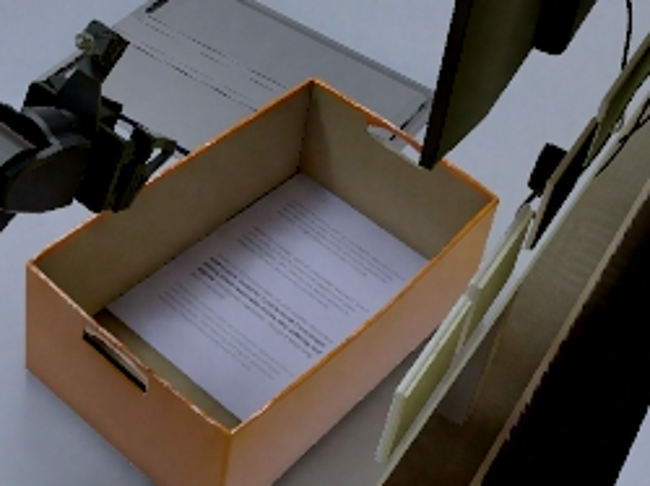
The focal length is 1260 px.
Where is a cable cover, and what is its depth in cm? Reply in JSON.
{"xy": [276, 48], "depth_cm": 160.1}
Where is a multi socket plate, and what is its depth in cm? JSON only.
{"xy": [612, 107], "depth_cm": 125.2}
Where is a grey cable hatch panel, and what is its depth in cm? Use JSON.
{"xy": [178, 53], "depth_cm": 156.3}
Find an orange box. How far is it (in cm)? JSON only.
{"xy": [172, 209], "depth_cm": 123.3}
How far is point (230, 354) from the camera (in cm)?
119.6
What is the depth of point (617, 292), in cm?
238.0
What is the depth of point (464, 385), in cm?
201.3
